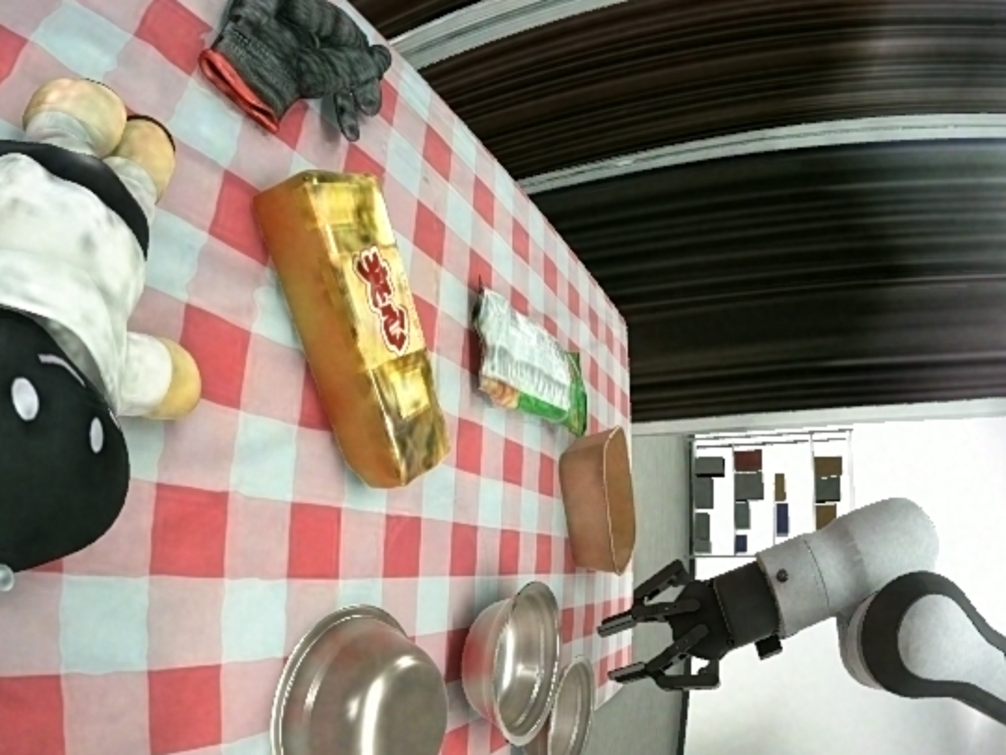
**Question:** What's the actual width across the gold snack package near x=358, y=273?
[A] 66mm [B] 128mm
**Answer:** A

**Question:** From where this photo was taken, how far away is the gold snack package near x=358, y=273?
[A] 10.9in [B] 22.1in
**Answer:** A

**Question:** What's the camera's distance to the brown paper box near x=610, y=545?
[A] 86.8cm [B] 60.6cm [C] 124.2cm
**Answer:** B

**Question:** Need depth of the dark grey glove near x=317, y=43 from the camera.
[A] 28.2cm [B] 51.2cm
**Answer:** A

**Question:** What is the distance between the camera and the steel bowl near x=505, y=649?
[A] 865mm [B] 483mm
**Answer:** B

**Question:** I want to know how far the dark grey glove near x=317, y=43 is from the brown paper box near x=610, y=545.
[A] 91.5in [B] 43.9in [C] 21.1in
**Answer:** C

